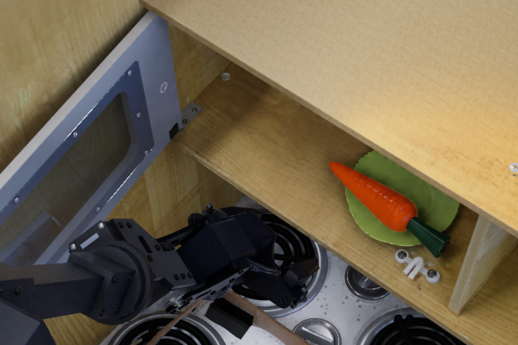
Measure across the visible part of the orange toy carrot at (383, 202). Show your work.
Physical span: about 12.6 cm
Opposite edges: (330, 162), (445, 249)
Apparent span = sqrt((445 - 330)^2 + (249 - 162)^2) = 144 px
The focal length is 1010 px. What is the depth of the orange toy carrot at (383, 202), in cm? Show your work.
Depth = focal length * physical span / apparent span = 1010 * 12.6 / 144 = 88.4 cm
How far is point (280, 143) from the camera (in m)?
0.909
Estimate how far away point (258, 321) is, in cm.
107.1
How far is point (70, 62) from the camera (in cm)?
75.3
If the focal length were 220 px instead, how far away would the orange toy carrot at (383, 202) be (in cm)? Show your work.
Depth = focal length * physical span / apparent span = 220 * 12.6 / 144 = 19.2 cm
